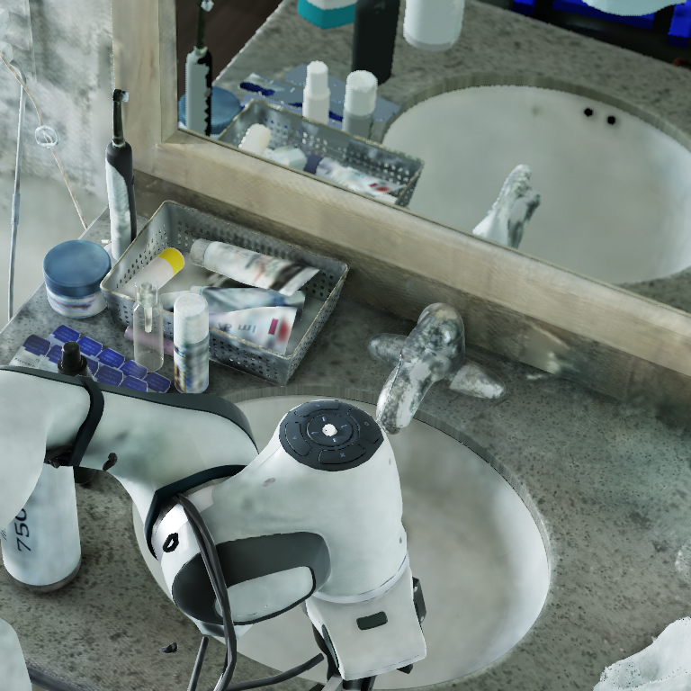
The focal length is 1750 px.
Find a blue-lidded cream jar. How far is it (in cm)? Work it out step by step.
Location: (76, 283)
Endpoints: (76, 239), (76, 318)
Span in pixels = 318 - 239 = 79 px
Physical span ≈ 8.6 cm
Distance from the camera = focal length * physical span / span in pixels = 1750 * 8.6 / 79 = 190.5 cm
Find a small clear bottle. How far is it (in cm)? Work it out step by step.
Location: (143, 354)
Endpoints: (134, 336), (162, 336)
Span in pixels = 162 - 134 = 28 px
Physical span ≈ 2.9 cm
Distance from the camera = focal length * physical span / span in pixels = 1750 * 2.9 / 28 = 181.2 cm
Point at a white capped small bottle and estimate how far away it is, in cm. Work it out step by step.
Location: (188, 372)
Endpoints: (174, 362), (208, 362)
Span in pixels = 208 - 174 = 34 px
Physical span ≈ 3.5 cm
Distance from the camera = focal length * physical span / span in pixels = 1750 * 3.5 / 34 = 180.1 cm
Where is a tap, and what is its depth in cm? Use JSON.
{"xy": [430, 329], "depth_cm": 173.7}
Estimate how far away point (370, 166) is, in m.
1.791
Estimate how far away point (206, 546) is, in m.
1.168
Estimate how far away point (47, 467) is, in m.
1.512
